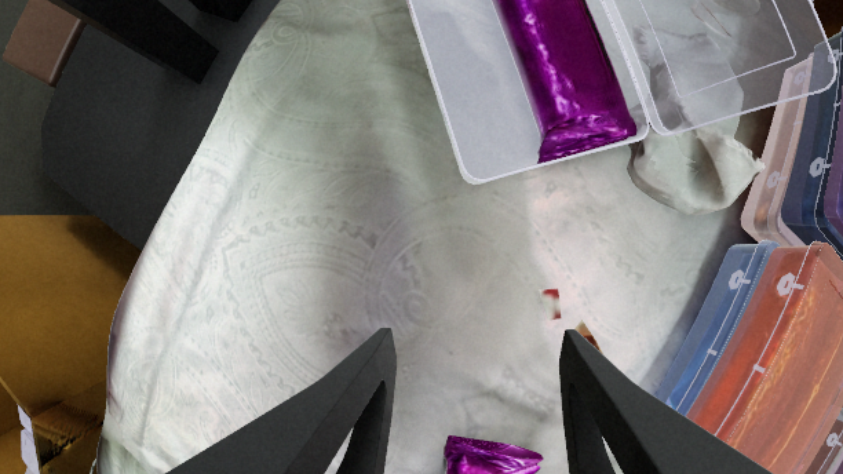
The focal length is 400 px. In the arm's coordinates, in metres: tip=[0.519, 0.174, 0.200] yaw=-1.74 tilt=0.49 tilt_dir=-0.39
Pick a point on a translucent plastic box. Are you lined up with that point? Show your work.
Translucent plastic box: at (737, 35)
Going straight down, the gripper lands at: (456, 288)
Error right in the picture ~ 0.115 m
Error up in the picture ~ 0.121 m
Picture right, in the arm's axes = (cos(yaw), sin(yaw)) = (cos(-1.74), sin(-1.74)) = (-0.168, -0.986)
Picture up, in the arm's axes = (-sin(yaw), cos(yaw)) = (0.986, -0.168)
Move = error right * picture right + error up * picture up = 0.115 * (-0.168, -0.986) + 0.121 * (0.986, -0.168) = (0.100, -0.134) m
Goal = tip + move = (0.519, 0.174) + (0.100, -0.134) = (0.619, 0.040) m
Length of the move = sqrt(0.100**2 + (-0.134)**2) = 0.167 m
Lined up (within 0.02 m)? 0.167 >= 0.02, so no
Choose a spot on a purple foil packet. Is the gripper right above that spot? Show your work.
Purple foil packet: at (496, 467)
Going straight down, the gripper lands at: (456, 288)
Error right in the picture ~ 0.021 m
Error up in the picture ~ -0.104 m
Picture right, in the arm's axes = (cos(yaw), sin(yaw)) = (cos(-1.74), sin(-1.74)) = (-0.168, -0.986)
Picture up, in the arm's axes = (-sin(yaw), cos(yaw)) = (0.986, -0.168)
Move = error right * picture right + error up * picture up = 0.021 * (-0.168, -0.986) + (-0.104) * (0.986, -0.168) = (-0.106, -0.003) m
Goal = tip + move = (0.519, 0.174) + (-0.106, -0.003) = (0.413, 0.171) m
Length of the move = sqrt((-0.106)**2 + (-0.003)**2) = 0.106 m
Lined up (within 0.02 m)? 0.106 >= 0.02, so no
